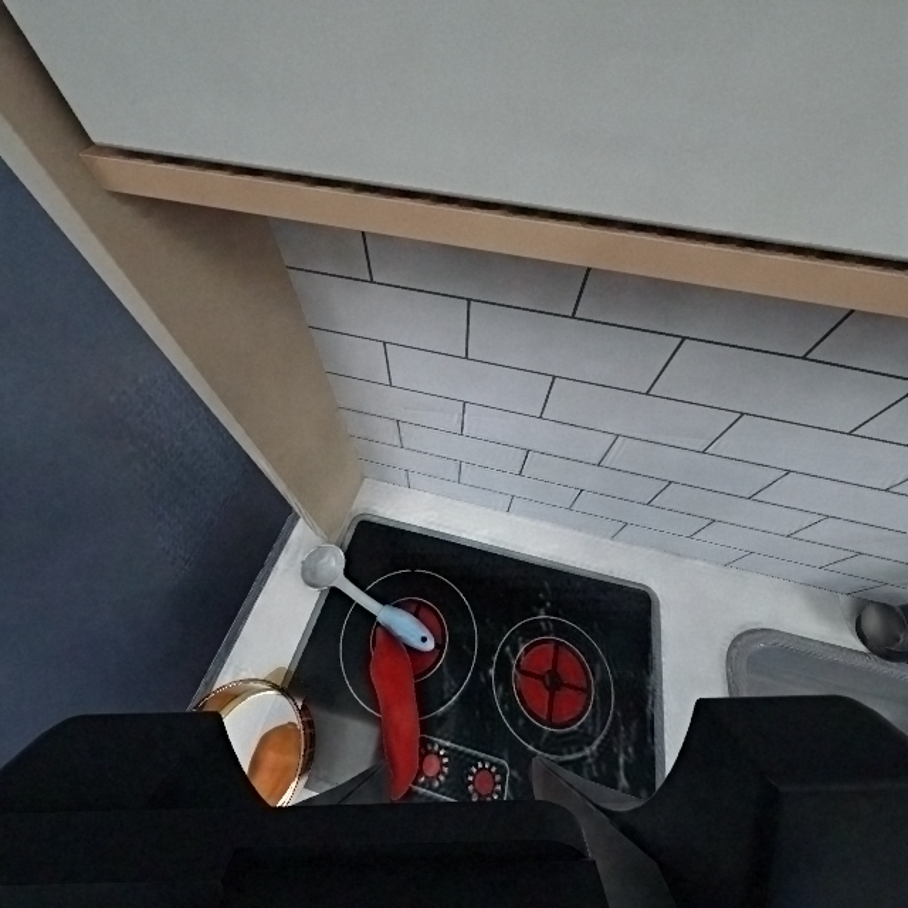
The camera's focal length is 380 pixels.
What advance is still needed to bring the fingertips level with the point at [329, 531]?

203 mm.

In the direction the fingers point, how far is the point at [71, 651] ahead of the jaws?

184 mm.

Please say distance from gripper finger tip until the point at [773, 397].

212 mm.

The point at [329, 531] — how much sideways and how much up or down to line up?

Left by 109 mm, then up by 2 mm.

In which direction and by how much should the end effector translate sideways to align with the red chili pepper?

Left by 41 mm.

how much further forward from the gripper tips to the red chili pepper

118 mm.

Give the straight-line distance between the spoon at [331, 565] and the tool tip.

227 mm.

